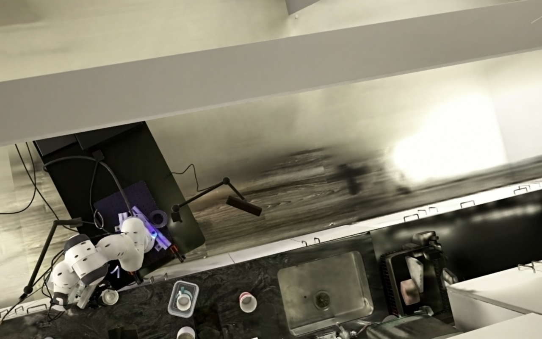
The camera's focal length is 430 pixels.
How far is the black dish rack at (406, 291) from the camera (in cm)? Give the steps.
Real size ~ 38.6 cm
Opposite edges: (386, 286), (450, 271)
Apparent size = sqrt((450 - 386)**2 + (286 - 271)**2) = 66 px
Distance = focal length * real size / apparent size = 430 * 38.6 / 66 = 251.5 cm
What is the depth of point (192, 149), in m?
3.328
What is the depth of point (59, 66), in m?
3.239
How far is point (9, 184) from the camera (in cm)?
310.1
